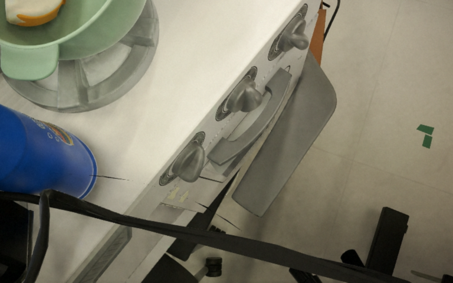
I need the width of the oven knob at pixel 243,99.
It measures about 0.029 m.
From this vantage point, how far off is the oven knob at pixel 243,99?
Somewhere near 0.323 m.
